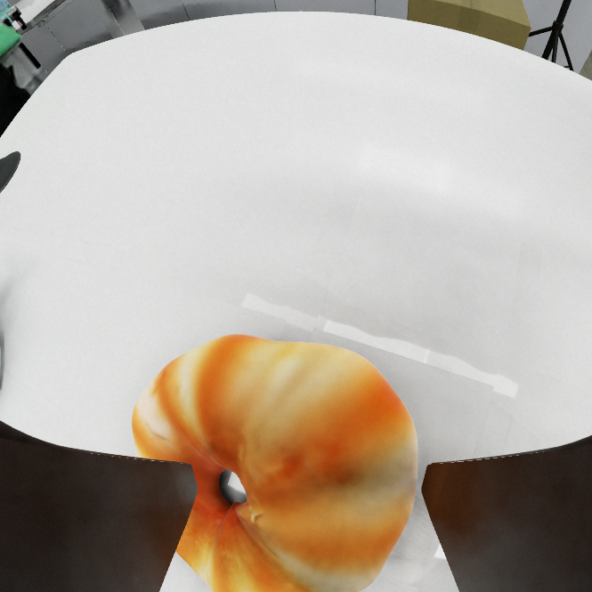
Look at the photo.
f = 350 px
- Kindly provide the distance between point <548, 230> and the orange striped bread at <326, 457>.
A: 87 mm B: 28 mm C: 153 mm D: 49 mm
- C
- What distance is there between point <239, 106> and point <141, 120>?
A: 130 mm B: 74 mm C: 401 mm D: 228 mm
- B
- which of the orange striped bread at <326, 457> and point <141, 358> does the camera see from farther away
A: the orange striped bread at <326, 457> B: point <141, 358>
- B
